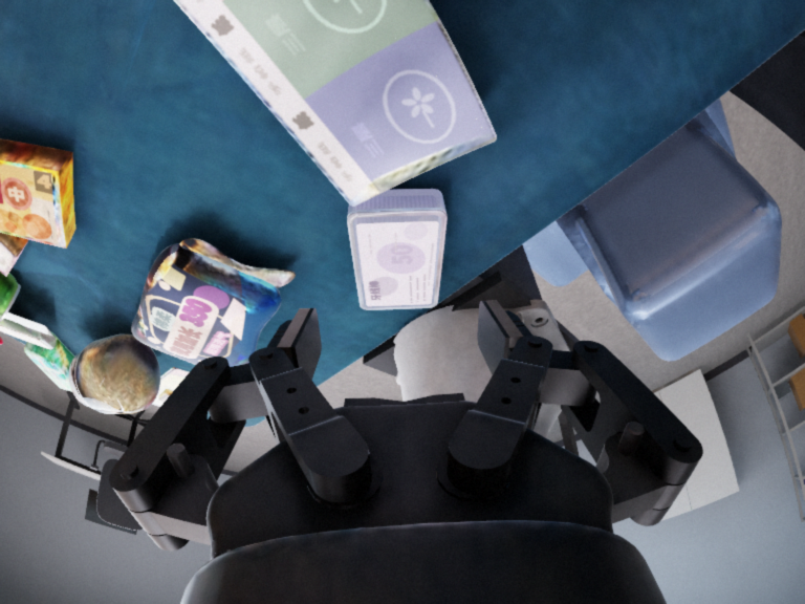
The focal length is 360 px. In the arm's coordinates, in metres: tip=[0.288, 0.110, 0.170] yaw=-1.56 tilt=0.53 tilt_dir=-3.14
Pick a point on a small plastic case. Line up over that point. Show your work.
Small plastic case: at (385, 253)
Spot straight below the gripper: (394, 219)
Error right in the picture ≈ -0.006 m
Error up in the picture ≈ -0.027 m
Picture right, in the arm's axes = (cos(yaw), sin(yaw)) = (cos(-1.56), sin(-1.56)) = (0.011, -1.000)
Picture up, in the arm's axes = (-sin(yaw), cos(yaw)) = (1.000, 0.011)
Move = error right × picture right + error up × picture up = -0.006 × (0.011, -1.000) + (-0.027) × (1.000, 0.011) = (-0.027, 0.006) m
New position = tip + move = (0.288, 0.110) + (-0.027, 0.006) = (0.261, 0.116) m
Length of the move = √((-0.027)² + 0.006²) = 0.028 m
Already lined up (within 0.02 m)? 0.028 ≥ 0.02, so no
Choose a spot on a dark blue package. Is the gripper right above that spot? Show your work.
Dark blue package: at (202, 324)
Spot straight below the gripper: (394, 219)
Error right in the picture ≈ -0.150 m
Error up in the picture ≈ -0.076 m
Picture right, in the arm's axes = (cos(yaw), sin(yaw)) = (cos(-1.56), sin(-1.56)) = (0.011, -1.000)
Picture up, in the arm's axes = (-sin(yaw), cos(yaw)) = (1.000, 0.011)
Move = error right × picture right + error up × picture up = -0.150 × (0.011, -1.000) + (-0.076) × (1.000, 0.011) = (-0.078, 0.149) m
New position = tip + move = (0.288, 0.110) + (-0.078, 0.149) = (0.210, 0.259) m
Length of the move = √((-0.078)² + 0.149²) = 0.168 m
Lined up (within 0.02 m)? 0.168 ≥ 0.02, so no
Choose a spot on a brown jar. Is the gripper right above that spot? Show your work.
Brown jar: at (116, 372)
Spot straight below the gripper: (394, 219)
Error right in the picture ≈ -0.284 m
Error up in the picture ≈ -0.130 m
Picture right, in the arm's axes = (cos(yaw), sin(yaw)) = (cos(-1.56), sin(-1.56)) = (0.011, -1.000)
Picture up, in the arm's axes = (-sin(yaw), cos(yaw)) = (1.000, 0.011)
Move = error right × picture right + error up × picture up = -0.284 × (0.011, -1.000) + (-0.130) × (1.000, 0.011) = (-0.133, 0.283) m
New position = tip + move = (0.288, 0.110) + (-0.133, 0.283) = (0.155, 0.393) m
Length of the move = √((-0.133)² + 0.283²) = 0.313 m
Lined up (within 0.02 m)? 0.313 ≥ 0.02, so no
